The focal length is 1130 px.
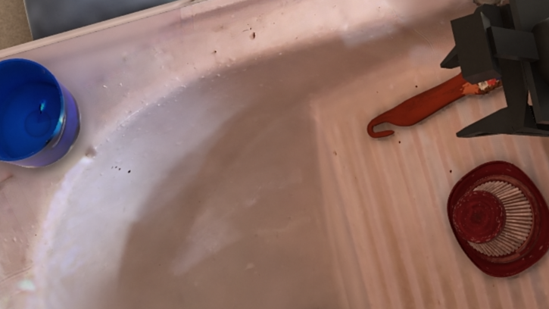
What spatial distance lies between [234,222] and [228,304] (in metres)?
0.090

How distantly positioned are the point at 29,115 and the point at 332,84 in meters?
0.298

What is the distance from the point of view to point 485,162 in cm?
105.8

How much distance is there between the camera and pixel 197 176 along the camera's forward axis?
3.944 feet

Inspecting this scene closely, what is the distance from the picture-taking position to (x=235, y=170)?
3.988 feet

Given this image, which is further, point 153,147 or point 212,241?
point 212,241

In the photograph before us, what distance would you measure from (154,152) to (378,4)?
27.4 centimetres

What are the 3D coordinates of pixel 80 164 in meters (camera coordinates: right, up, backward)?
(-0.183, -0.010, -1.079)

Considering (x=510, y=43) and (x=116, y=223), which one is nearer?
(x=510, y=43)

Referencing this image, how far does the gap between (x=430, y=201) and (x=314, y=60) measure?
177 millimetres

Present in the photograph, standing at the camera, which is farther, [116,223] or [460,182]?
[116,223]

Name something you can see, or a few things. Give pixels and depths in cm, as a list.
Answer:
- blue tub (38, 133): 108.8 cm
- red cone filter (503, 241): 99.8 cm

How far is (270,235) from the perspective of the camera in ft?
4.103

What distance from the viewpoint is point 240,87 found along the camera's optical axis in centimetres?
111.3

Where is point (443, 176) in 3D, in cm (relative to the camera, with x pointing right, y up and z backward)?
(16.2, -2.1, -107.8)

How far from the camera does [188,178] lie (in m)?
1.198

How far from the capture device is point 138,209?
46.35 inches

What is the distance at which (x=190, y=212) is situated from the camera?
1218 millimetres
